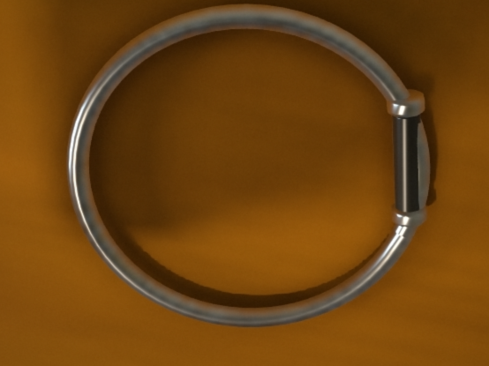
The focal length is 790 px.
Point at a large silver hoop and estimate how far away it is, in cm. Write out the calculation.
Location: (407, 123)
Opposite edges: (66, 165), (429, 165)
Span in the image = 429 - 66 = 363 px
Real span ≈ 5.0 cm
Distance from the camera = focal length * real span / span in the image = 790 * 5.0 / 363 = 10.9 cm
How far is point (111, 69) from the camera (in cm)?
10.3
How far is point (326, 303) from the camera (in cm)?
12.0
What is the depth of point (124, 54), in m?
0.103
